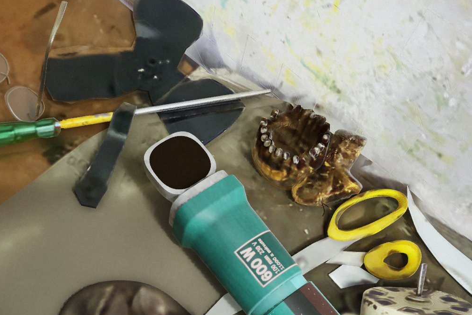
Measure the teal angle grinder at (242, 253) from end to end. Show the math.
Physical size: about 12.3 cm
Endpoints: (195, 195), (281, 300)
Size in pixels = sqrt((281 - 195)^2 + (300 - 195)^2) = 136 px
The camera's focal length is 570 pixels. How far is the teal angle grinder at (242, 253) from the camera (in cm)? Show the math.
Depth = focal length * physical size / size in pixels = 570 * 12.3 / 136 = 51.6 cm
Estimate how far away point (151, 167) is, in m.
0.56
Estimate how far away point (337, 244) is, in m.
0.60
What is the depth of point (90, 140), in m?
0.66
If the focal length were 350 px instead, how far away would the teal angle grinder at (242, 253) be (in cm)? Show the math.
Depth = focal length * physical size / size in pixels = 350 * 12.3 / 136 = 31.7 cm
